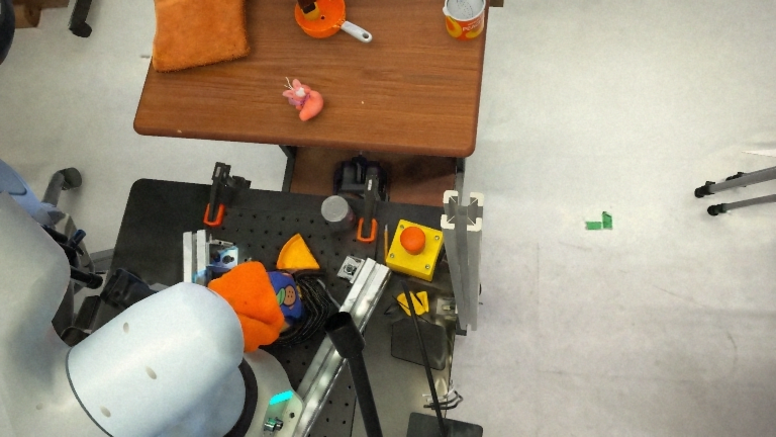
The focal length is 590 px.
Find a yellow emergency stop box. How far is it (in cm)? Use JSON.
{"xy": [420, 247], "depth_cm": 85.4}
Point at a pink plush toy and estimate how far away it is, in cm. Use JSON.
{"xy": [304, 96], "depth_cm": 98.1}
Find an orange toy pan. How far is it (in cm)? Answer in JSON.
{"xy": [336, 13], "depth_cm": 105.0}
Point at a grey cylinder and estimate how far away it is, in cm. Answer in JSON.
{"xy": [344, 216], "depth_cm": 91.0}
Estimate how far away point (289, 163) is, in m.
1.745
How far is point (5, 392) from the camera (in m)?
0.456
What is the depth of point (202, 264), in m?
0.941
